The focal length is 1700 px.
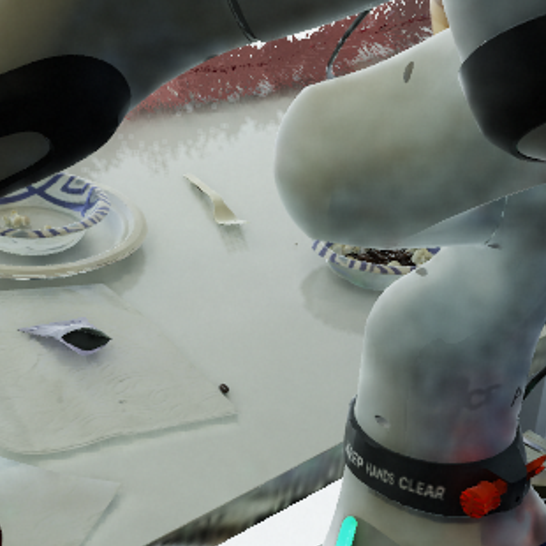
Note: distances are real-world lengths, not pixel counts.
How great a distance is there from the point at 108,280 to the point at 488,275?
0.561 m

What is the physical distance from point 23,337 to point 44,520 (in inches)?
10.53

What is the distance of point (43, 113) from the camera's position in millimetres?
665

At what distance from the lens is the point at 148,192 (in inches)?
68.88

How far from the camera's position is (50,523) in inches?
48.33

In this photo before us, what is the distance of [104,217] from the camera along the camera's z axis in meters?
1.675

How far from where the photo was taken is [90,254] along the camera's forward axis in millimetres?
1606

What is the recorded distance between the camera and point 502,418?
3.677 ft

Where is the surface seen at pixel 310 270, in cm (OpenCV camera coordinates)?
(3.6, -0.2, 162.5)

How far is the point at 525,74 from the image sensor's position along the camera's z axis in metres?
0.706

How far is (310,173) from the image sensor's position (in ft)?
3.339

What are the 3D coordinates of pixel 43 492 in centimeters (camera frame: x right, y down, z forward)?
(-17.3, 16.4, 126.2)

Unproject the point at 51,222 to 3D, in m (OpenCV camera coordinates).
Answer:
(-0.215, -0.049, 1.655)

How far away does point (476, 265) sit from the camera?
110.7 cm
